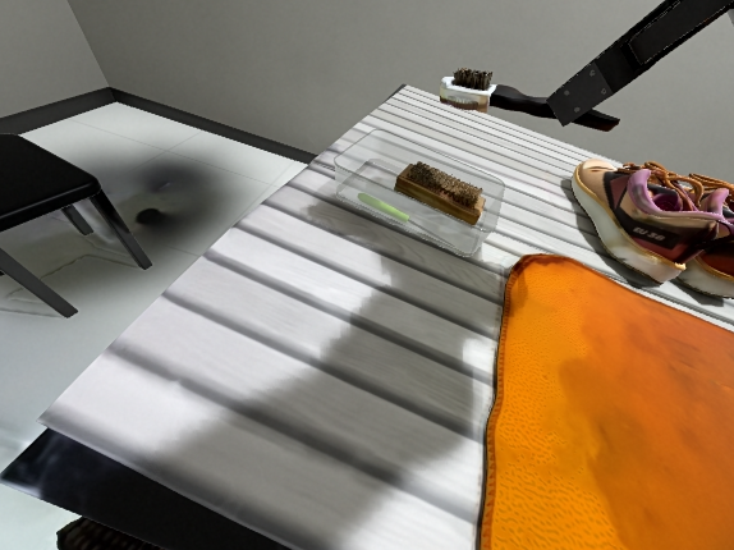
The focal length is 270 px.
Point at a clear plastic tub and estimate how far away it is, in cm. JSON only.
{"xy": [376, 166], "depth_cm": 36.3}
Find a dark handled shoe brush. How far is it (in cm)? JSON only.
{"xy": [469, 82], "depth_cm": 24.5}
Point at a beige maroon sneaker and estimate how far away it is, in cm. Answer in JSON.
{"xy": [663, 242], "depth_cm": 30.3}
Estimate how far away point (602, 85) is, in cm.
18.2
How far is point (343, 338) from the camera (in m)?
0.20
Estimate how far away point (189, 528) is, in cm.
12.6
